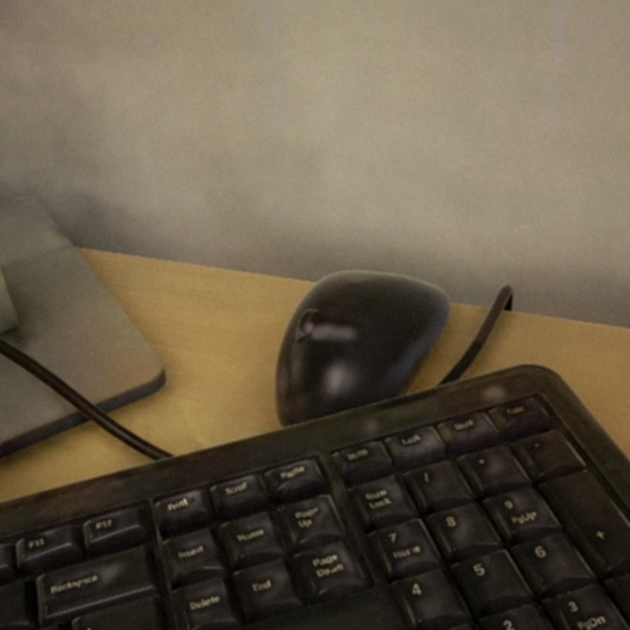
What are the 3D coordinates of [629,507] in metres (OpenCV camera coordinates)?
(0.095, 0.059, 0.274)

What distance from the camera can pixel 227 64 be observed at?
48.0 cm

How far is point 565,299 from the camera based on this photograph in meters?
0.472

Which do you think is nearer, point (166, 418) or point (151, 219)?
point (166, 418)

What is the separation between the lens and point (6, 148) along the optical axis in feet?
1.933

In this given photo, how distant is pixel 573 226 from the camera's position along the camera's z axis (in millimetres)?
448

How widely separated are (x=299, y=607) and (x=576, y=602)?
0.077 metres

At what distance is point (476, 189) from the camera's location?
1.506 feet

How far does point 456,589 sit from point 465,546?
0.014m

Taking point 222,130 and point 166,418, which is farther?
point 222,130

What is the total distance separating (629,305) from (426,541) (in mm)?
242

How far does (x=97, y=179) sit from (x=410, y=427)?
0.340 m

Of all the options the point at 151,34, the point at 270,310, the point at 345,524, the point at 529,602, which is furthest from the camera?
the point at 151,34

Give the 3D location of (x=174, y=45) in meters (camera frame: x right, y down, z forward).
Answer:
(-0.078, -0.149, 0.488)

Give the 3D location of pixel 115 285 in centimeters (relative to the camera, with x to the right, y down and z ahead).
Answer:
(-10.7, -1.6, 46.6)

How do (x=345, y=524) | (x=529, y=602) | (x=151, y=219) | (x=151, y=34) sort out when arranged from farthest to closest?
(x=151, y=219)
(x=151, y=34)
(x=345, y=524)
(x=529, y=602)

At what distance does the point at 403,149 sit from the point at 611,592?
271 mm

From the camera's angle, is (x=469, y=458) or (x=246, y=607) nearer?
(x=246, y=607)

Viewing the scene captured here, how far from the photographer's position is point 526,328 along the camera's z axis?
0.395 metres

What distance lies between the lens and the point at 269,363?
39.2 centimetres

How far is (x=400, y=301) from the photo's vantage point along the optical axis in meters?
0.362

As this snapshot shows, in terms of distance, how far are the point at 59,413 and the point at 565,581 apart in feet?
0.695

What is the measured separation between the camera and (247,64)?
1.559 feet
